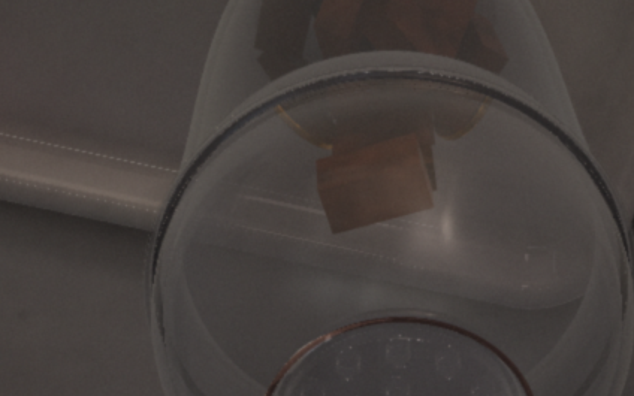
estimated depth of the spot at pixel (14, 232): 44.3 centimeters.
the spot at pixel (32, 305) z-depth: 45.5 centimeters.
lens-to-spot at pixel (62, 296) distance: 45.3 centimeters.
the spot at pixel (631, 66) z distance from camera: 40.6 centimeters.
the spot at pixel (100, 272) camera depth: 44.9 centimeters.
camera range to the spot at pixel (17, 277): 45.0 centimeters.
depth to the spot at pixel (5, 91): 41.8 centimeters.
the spot at pixel (5, 91) / the spot at pixel (17, 277) distance: 6.7 centimeters.
